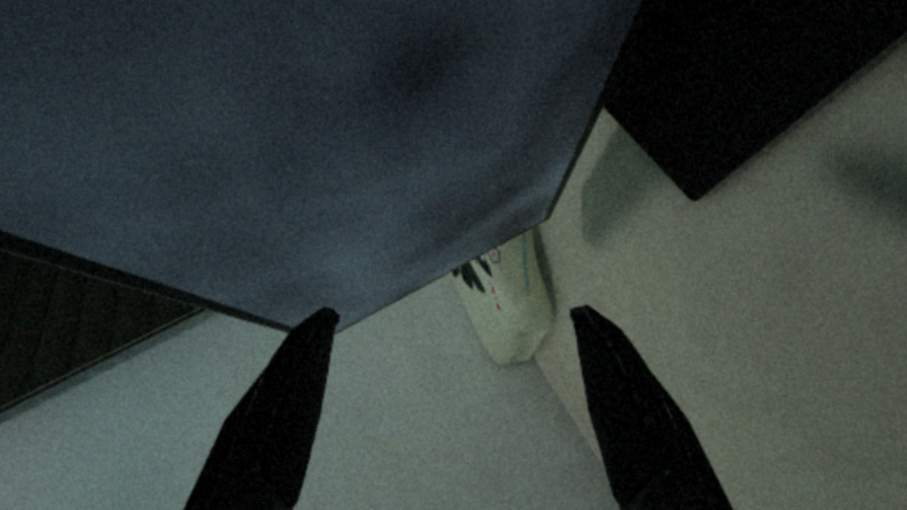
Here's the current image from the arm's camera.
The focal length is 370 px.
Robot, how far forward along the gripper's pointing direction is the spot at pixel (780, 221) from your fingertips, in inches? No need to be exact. 3in.
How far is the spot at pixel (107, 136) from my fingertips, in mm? 106mm.
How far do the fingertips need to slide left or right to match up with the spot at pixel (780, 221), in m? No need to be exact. Right: 0.19m.
